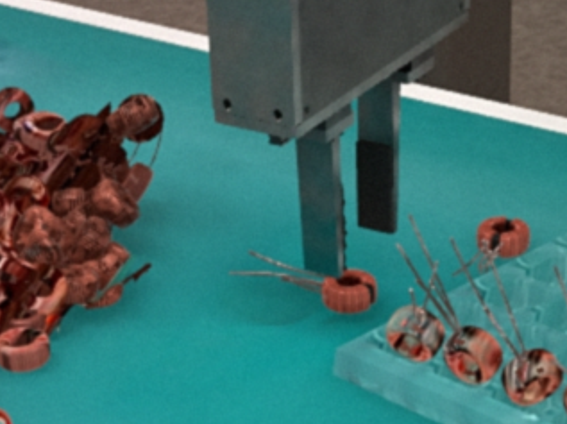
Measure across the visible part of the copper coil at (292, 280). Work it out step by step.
Actual span ≈ 7.3 cm
Edge pixels: (238, 271), (377, 296)
Span in pixels = sqrt((377 - 238)^2 + (296 - 271)^2) = 141 px
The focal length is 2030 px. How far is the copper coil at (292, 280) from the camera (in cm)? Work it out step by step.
Distance from the camera = focal length * actual span / span in pixels = 2030 * 7.3 / 141 = 105.1 cm
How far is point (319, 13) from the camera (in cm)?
88.1
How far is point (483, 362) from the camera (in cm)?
91.8
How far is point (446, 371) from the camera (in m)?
0.94
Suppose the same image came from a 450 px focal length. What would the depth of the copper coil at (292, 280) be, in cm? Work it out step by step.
Distance from the camera = focal length * actual span / span in pixels = 450 * 7.3 / 141 = 23.3 cm
